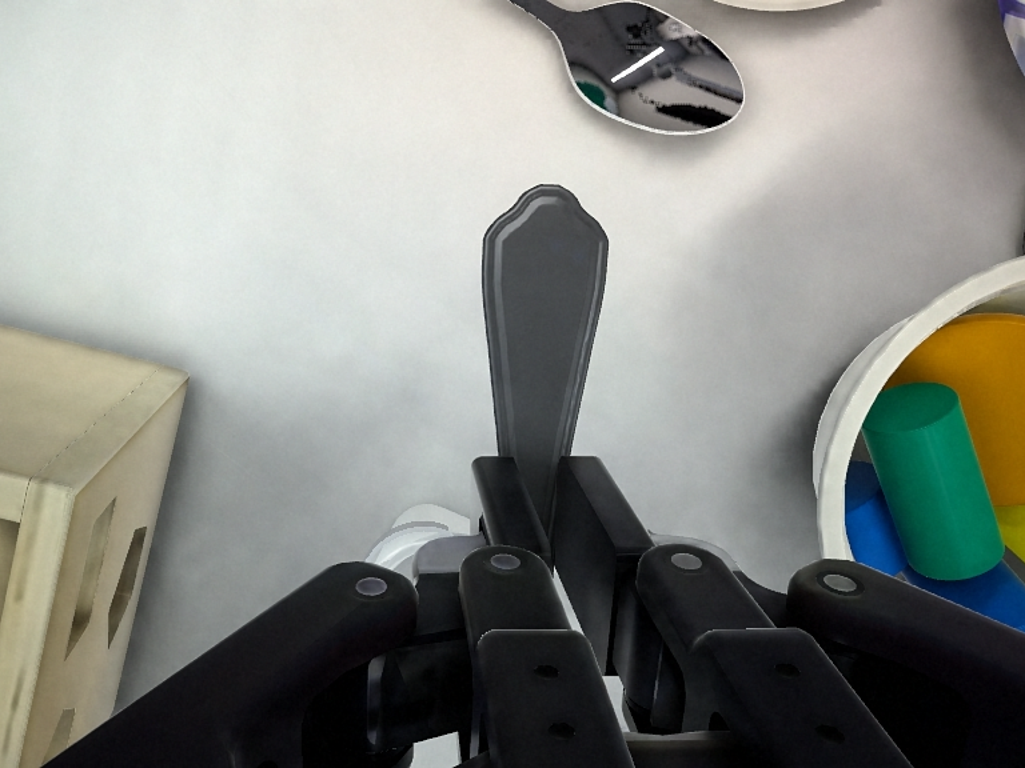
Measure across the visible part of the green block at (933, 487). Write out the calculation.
Actual span ≈ 6.6 cm
Endpoints: (901, 385), (962, 579)
Apparent span = sqrt((962 - 901)^2 + (579 - 385)^2) = 203 px
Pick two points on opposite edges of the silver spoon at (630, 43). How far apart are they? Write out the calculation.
Actual span ≈ 3.8 cm
Endpoints: (597, 110), (650, 5)
Apparent span = sqrt((650 - 597)^2 + (110 - 5)^2) = 118 px
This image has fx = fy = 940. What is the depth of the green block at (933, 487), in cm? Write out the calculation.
Distance from the camera = focal length * actual span / apparent span = 940 * 6.6 / 203 = 30.6 cm
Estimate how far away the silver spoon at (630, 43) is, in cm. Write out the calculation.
Distance from the camera = focal length * actual span / apparent span = 940 * 3.8 / 118 = 30.3 cm
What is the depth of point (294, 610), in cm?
11.3
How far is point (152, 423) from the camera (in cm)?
28.5
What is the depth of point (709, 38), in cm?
32.4
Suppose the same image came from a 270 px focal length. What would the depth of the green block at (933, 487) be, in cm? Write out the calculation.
Distance from the camera = focal length * actual span / apparent span = 270 * 6.6 / 203 = 8.8 cm
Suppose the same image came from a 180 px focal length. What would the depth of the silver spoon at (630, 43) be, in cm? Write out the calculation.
Distance from the camera = focal length * actual span / apparent span = 180 * 3.8 / 118 = 5.8 cm
